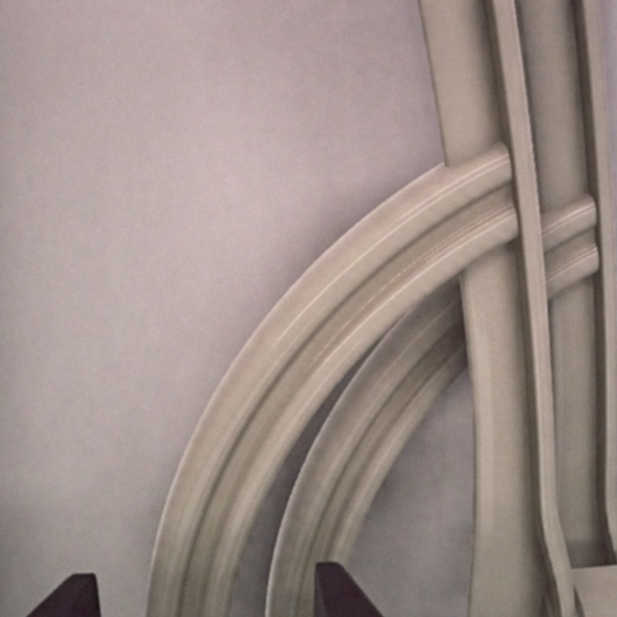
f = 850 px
[INFO] lateral correction for the spot at pixel 575,416: right
[INFO] lateral correction for the spot at pixel 573,377: right
[INFO] lateral correction for the spot at pixel 552,213: right
[INFO] remaining stroke from the fingertips to the spot at pixel 573,377: 1.3 cm
[INFO] the spot at pixel 575,416 forward distance from tips along the gripper's pointing direction: 1.3 cm
[INFO] Fingers up or down in cam image for the spot at pixel 573,377: up
